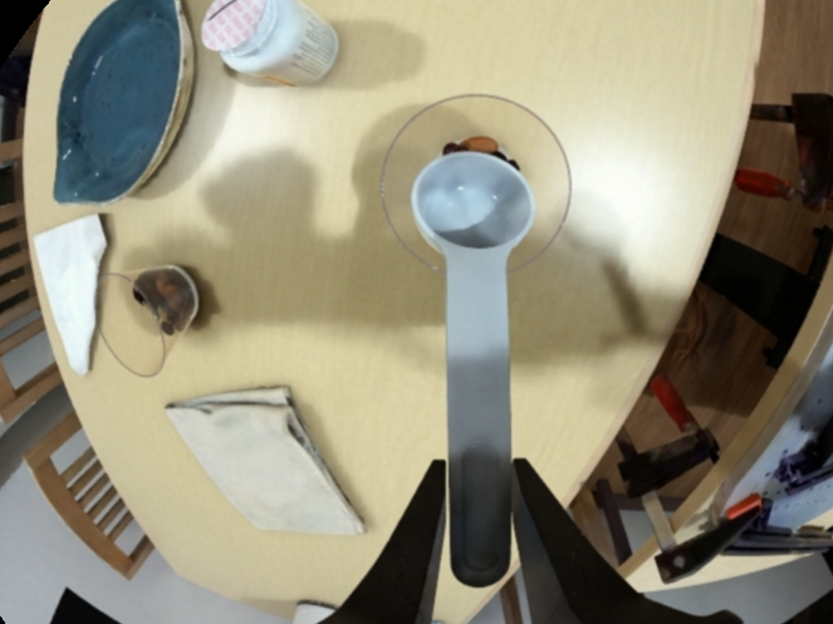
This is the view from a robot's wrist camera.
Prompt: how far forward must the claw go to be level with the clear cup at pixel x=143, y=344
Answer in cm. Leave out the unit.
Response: 12.9

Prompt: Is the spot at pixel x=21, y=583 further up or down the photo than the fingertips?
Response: down

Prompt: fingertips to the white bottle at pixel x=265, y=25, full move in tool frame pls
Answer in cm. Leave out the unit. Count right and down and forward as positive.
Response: (-9.2, -16.1, 9.1)

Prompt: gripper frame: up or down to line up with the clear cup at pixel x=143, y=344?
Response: down

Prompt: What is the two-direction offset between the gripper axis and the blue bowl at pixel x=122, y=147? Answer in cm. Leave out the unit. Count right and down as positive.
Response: (-28.0, -13.7)

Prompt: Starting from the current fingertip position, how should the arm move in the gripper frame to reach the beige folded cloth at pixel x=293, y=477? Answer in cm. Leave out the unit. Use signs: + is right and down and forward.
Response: (-17.2, 20.3, 14.2)

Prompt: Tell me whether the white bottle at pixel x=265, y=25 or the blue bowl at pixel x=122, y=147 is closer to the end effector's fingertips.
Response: white bottle

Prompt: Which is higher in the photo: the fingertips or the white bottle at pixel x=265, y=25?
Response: the white bottle at pixel x=265, y=25

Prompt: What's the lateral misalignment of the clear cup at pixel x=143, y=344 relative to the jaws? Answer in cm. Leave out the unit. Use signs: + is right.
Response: -27.6

